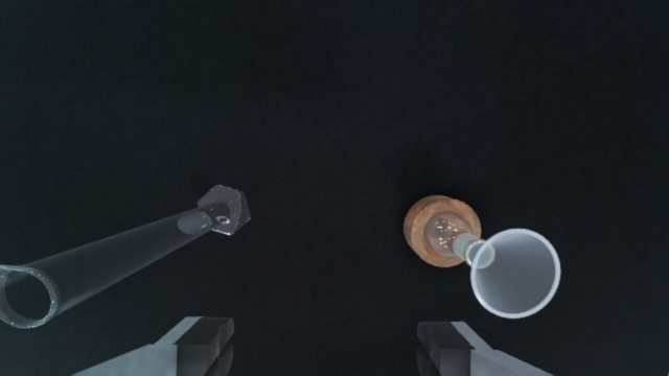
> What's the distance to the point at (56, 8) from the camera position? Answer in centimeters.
27.5 cm
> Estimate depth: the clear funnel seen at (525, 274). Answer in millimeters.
188 mm
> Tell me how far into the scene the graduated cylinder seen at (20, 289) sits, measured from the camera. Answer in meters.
0.112 m
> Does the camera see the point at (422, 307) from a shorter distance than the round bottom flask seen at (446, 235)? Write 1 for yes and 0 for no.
0
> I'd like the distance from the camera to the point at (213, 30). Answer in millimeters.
278 mm
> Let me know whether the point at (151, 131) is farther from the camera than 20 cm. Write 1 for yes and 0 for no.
1
